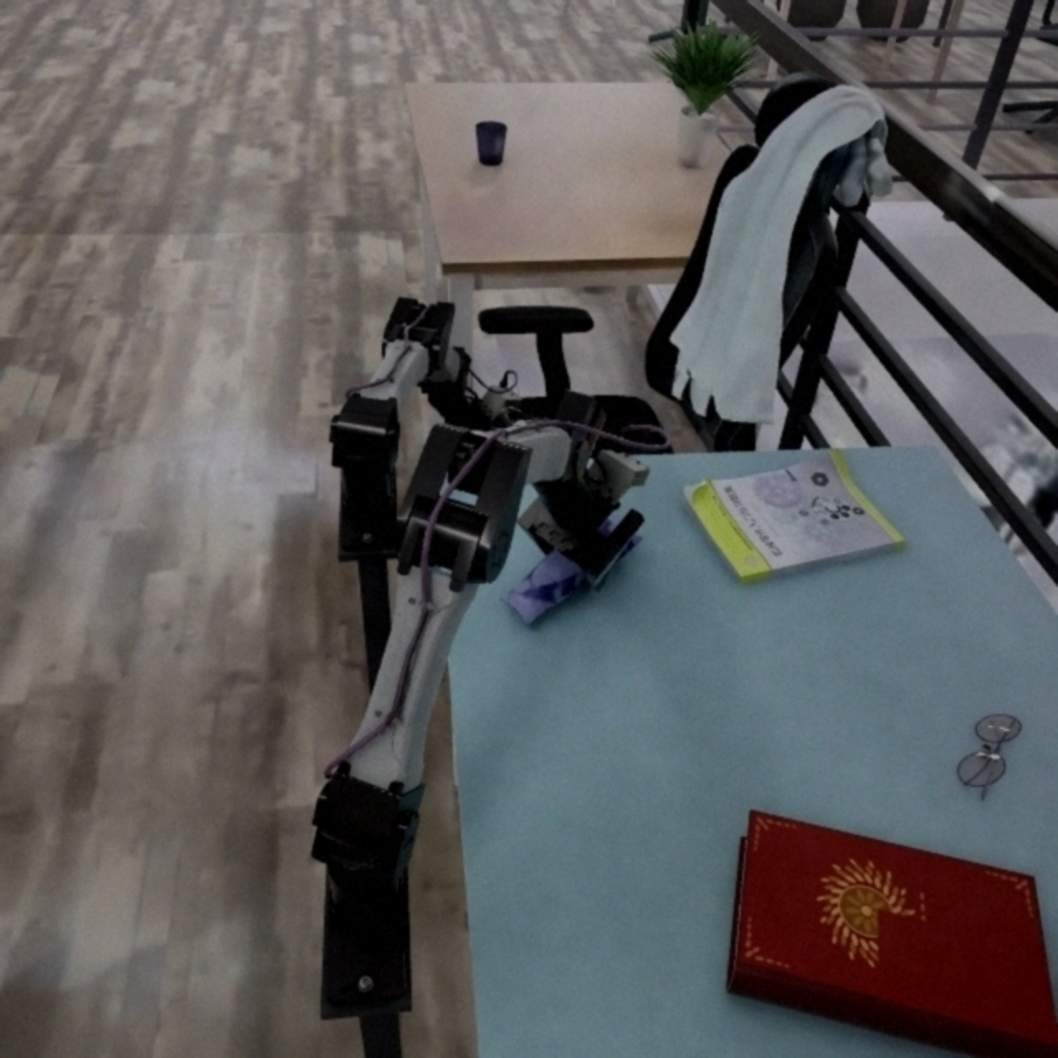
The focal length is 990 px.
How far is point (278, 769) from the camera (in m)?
1.960
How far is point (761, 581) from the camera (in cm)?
133.0
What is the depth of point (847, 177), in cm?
158.9
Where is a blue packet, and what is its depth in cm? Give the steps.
Pixel: (528, 599)
Edge pixels: (529, 572), (557, 602)
Span in the image = √((557 − 529)² + (602 − 572)²) = 41 px
Actual span ≈ 5.4 cm
Depth = focal length × actual span ÷ span in the image = 990 × 5.4 ÷ 41 = 130.4 cm
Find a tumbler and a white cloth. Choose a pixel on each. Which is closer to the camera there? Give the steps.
Tumbler: at (491, 156), depth ≈ 238.2 cm
White cloth: at (746, 306), depth ≈ 169.3 cm
Compare the depths: 169.3 < 238.2
Closer to the camera: white cloth
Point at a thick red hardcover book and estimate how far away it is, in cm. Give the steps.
Pixel: (913, 949)
Edge pixels: (734, 903), (1049, 978)
Span in the image = √((1049 − 734)² + (978 − 903)²) = 324 px
Actual span ≈ 28.1 cm
Depth = focal length × actual span ÷ span in the image = 990 × 28.1 ÷ 324 = 85.9 cm
